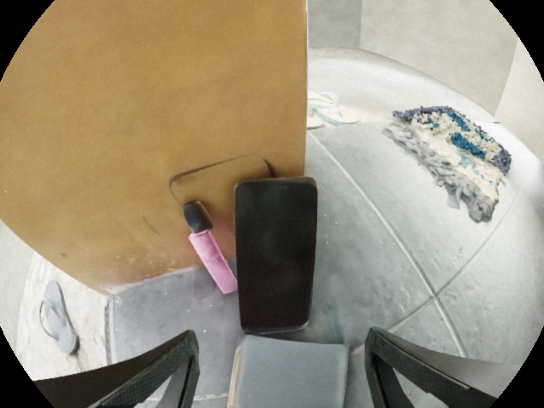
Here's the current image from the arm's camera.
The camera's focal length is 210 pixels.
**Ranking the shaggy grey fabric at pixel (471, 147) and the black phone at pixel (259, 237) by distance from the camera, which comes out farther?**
shaggy grey fabric

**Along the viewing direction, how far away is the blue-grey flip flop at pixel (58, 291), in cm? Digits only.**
31.3

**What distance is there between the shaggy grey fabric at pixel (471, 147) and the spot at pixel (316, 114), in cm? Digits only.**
47.1

